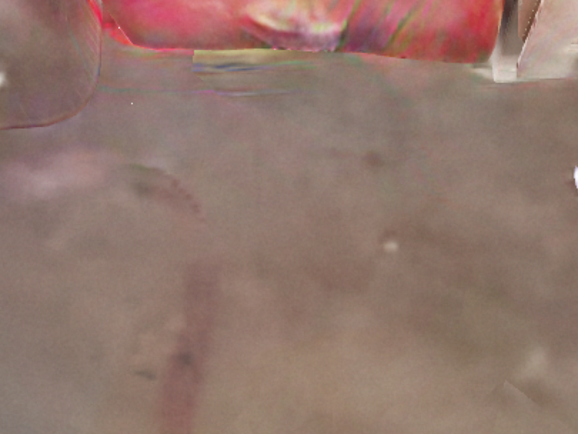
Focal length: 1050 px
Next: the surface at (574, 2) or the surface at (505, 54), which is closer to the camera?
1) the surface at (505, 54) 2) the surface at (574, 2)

2)

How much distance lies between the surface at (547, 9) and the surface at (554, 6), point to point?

0.6cm

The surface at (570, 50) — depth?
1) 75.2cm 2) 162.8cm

1)

